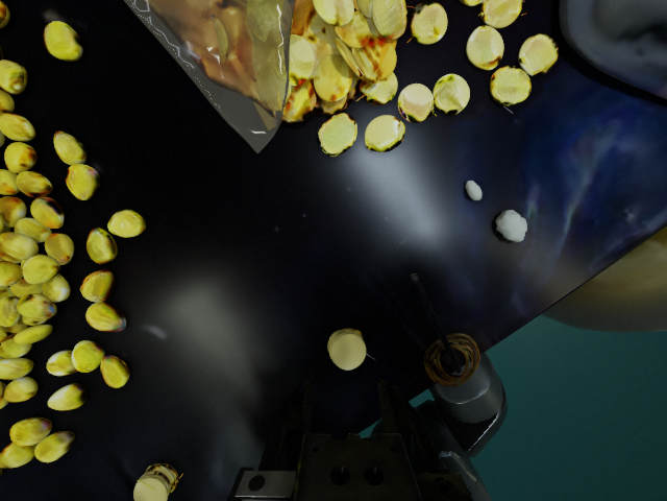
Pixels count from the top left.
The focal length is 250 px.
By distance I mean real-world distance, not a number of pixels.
* **point 571,287 to point 50,49 straight line:** 0.505 m.
* **point 96,123 range from camera:** 0.225 m.
* **distant one of point 335,431, point 622,378:** Point 622,378.
* **point 344,169 z distance from camera:** 0.229 m.
* **point 571,287 range from camera:** 0.241 m.
* **range point 344,169 to point 40,70:** 0.279 m.
* **point 50,49 distance from lens:** 0.209 m.
* **depth at point 40,70:** 0.220 m.
